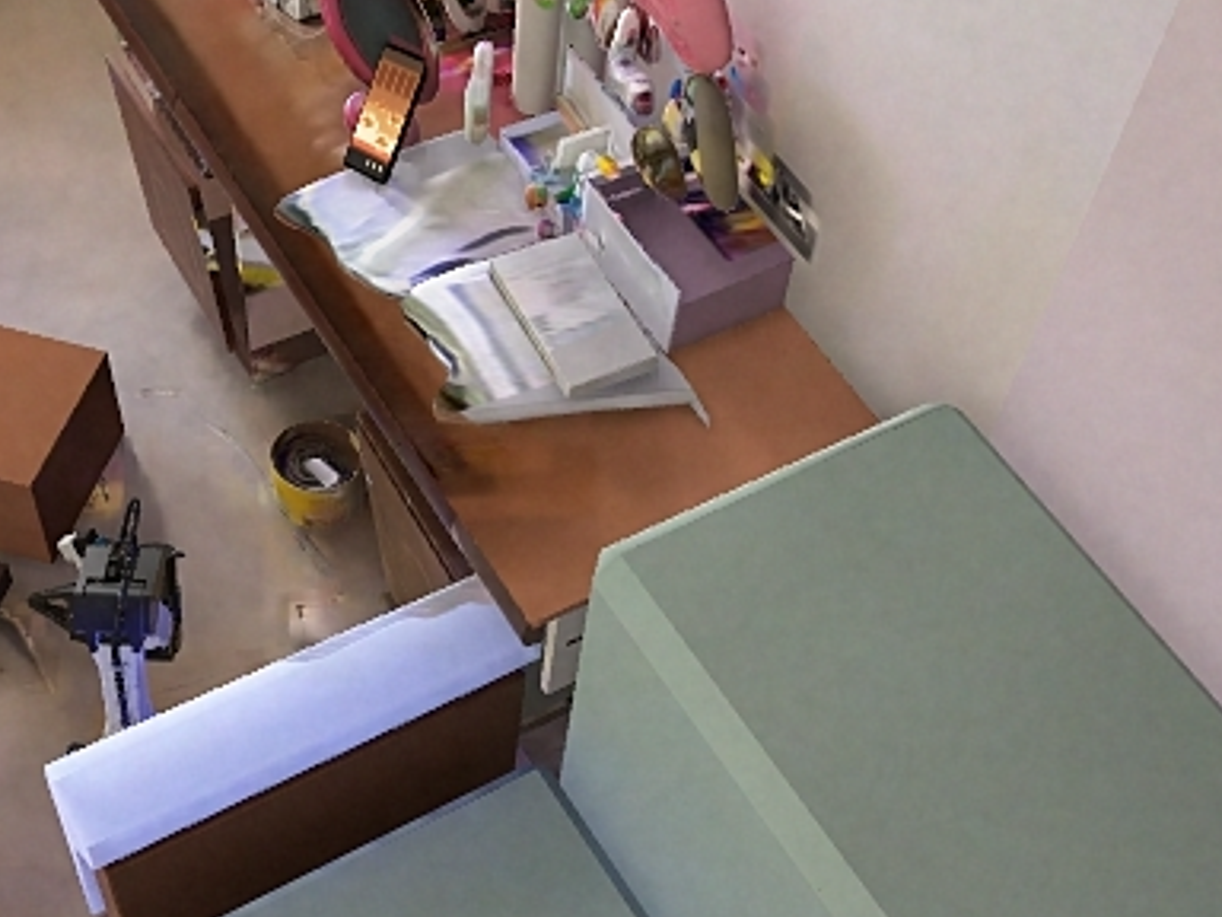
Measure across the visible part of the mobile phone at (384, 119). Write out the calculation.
True size: about 16.0 cm
Edges: (364, 174), (409, 51)
Apparent size = sqrt((409 - 364)^2 + (174 - 51)^2) = 131 px
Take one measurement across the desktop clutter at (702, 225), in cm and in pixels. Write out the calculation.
True size: about 40.2 cm
Edges: (555, 92), (785, 300)
Apparent size = sqrt((785 - 555)^2 + (300 - 92)^2) = 310 px
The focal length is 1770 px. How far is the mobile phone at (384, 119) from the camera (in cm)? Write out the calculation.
Distance from the camera = focal length * true size / apparent size = 1770 * 16.0 / 131 = 216.2 cm
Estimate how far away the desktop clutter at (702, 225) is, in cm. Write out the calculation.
Distance from the camera = focal length * true size / apparent size = 1770 * 40.2 / 310 = 229.5 cm
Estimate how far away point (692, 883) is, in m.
1.921
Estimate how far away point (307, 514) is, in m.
2.692
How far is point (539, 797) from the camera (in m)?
2.100
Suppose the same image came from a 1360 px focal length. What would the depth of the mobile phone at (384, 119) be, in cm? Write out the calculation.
Distance from the camera = focal length * true size / apparent size = 1360 * 16.0 / 131 = 166.1 cm
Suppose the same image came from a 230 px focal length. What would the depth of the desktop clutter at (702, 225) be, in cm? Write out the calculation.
Distance from the camera = focal length * true size / apparent size = 230 * 40.2 / 310 = 29.8 cm
